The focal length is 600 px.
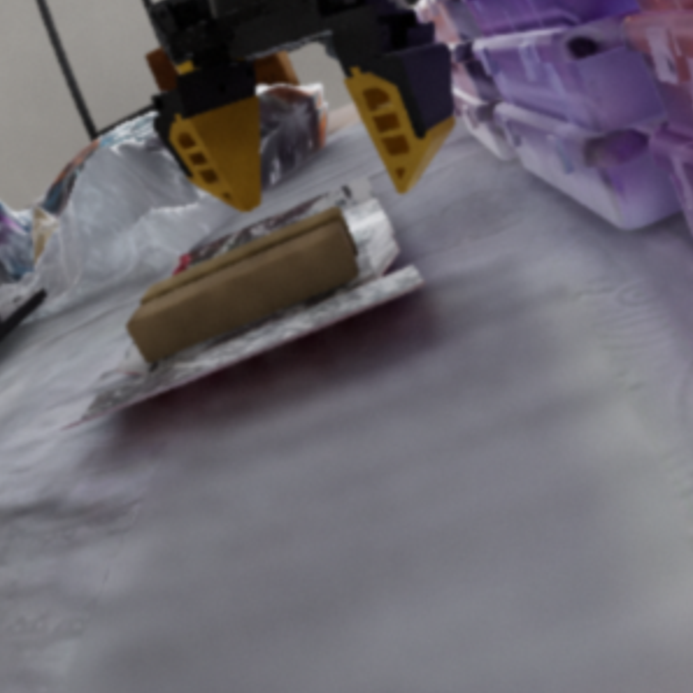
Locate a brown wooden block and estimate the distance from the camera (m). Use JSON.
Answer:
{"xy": [310, 266], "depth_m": 0.274}

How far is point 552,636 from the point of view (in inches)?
3.77

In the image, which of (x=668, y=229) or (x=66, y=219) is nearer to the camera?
(x=668, y=229)

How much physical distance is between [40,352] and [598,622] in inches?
17.15

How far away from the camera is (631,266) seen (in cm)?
19.0

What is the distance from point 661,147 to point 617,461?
108mm

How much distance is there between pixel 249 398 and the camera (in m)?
0.23

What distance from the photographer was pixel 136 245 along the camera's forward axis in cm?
49.8

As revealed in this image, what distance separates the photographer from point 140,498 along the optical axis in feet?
0.63

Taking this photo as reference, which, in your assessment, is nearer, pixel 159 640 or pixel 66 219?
pixel 159 640

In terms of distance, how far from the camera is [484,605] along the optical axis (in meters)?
0.11

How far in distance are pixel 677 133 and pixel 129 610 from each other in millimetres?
218

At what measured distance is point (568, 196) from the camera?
26.9cm

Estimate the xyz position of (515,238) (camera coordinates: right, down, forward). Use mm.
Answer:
(74, -47, 253)

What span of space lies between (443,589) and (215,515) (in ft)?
0.26

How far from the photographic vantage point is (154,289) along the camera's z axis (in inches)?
12.24

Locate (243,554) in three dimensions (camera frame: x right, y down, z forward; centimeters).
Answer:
(-2.8, 5.5, 15.1)

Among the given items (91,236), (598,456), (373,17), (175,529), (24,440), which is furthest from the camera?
(91,236)
